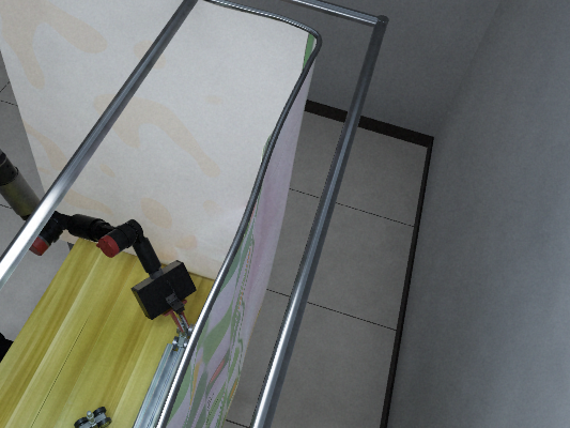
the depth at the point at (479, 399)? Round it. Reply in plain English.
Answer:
Around 4 feet.
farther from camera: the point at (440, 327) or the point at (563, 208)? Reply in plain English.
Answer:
Looks like the point at (440, 327).
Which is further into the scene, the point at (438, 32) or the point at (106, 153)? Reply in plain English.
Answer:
The point at (438, 32) is further.
